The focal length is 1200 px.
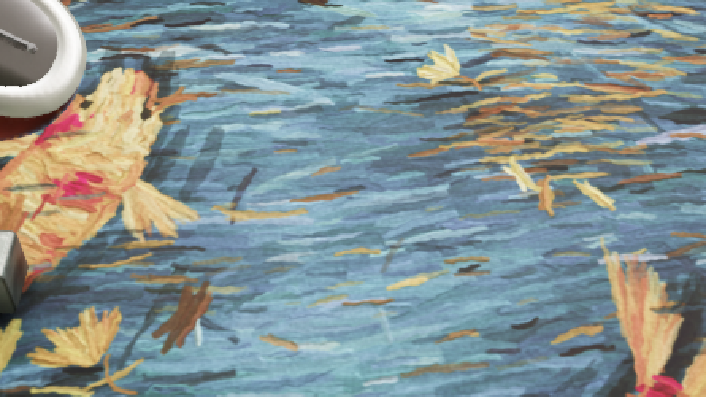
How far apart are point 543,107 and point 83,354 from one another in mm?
230

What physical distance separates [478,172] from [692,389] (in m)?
0.13

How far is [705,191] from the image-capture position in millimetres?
513

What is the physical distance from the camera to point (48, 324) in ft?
1.50

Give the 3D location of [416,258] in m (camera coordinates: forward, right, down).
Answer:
(0.486, 0.026, 0.024)

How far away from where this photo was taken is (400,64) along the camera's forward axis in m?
0.55

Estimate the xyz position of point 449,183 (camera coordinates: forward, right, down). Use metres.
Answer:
(0.510, 0.041, -0.006)

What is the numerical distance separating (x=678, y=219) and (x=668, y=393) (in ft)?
0.27

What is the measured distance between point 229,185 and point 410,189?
7.6 centimetres

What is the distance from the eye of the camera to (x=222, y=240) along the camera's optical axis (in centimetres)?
48.7

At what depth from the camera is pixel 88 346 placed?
1.488 feet

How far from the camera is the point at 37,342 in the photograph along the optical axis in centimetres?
45.4

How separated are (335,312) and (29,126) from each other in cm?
23.0

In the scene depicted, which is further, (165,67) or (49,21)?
(165,67)

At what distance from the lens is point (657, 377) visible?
45.7 cm

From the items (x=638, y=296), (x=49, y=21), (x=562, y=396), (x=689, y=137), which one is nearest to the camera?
(x=49, y=21)

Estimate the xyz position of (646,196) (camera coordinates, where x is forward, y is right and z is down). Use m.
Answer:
(0.510, 0.125, -0.001)

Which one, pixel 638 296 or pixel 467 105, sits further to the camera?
pixel 467 105

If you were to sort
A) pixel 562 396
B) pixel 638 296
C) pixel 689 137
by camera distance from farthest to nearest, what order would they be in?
1. pixel 689 137
2. pixel 638 296
3. pixel 562 396

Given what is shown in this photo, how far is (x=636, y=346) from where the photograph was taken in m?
0.46

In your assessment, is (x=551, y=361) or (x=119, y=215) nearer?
(x=551, y=361)

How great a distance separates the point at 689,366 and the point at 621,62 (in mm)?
161

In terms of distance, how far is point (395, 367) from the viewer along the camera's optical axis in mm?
454
